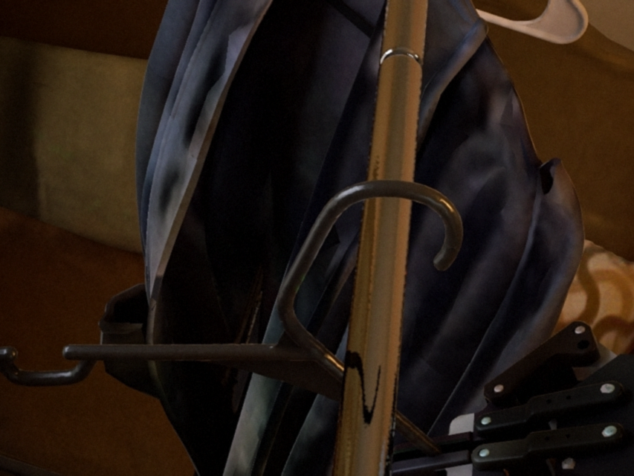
[request] If you stretched a string from the clothes rack at (379,297) straight to the white coat hanger at (569,17), how long would it be? Round it.
[reply] 67 cm.
[request] Depth of the white coat hanger at (569,17) from the viewer? Round it.
[reply] 124 cm.
[request] how far away is the surface at (238,87) from the camera in this shot
Round it.
[reply] 125 cm.
[request] How far back from the lens is the dark coat hanger at (308,353)? Round it.
[reply] 64 cm.
[request] How far away does the clothes rack at (379,297) sit from the point where this was shot? Round it.
[reply] 63 cm.
[request] Of the surface at (288,379) and the surface at (438,407), which one is farther from the camera?
[reply] The surface at (438,407).
